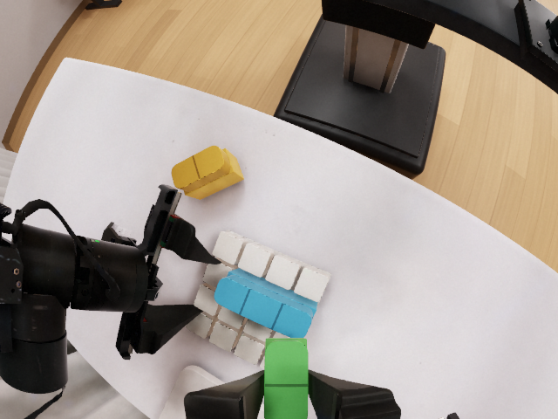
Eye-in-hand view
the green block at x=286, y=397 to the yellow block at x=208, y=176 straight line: 20.7 cm
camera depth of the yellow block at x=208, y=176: 25.8 cm
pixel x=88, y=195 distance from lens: 35.3 cm
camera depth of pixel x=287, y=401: 13.5 cm
